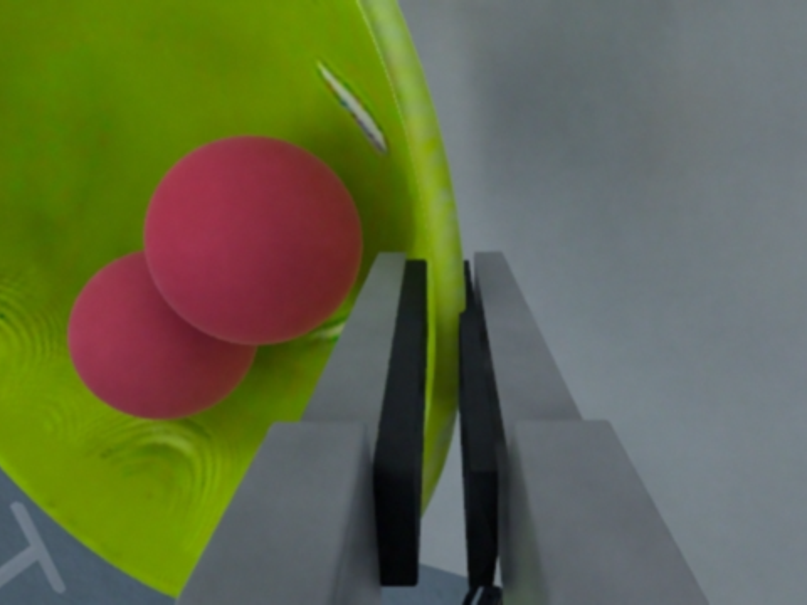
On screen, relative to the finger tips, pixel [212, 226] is higher.
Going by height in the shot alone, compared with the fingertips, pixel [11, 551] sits lower.
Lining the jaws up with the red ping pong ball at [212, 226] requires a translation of 3.6 centimeters left and 0.8 centimeters up.
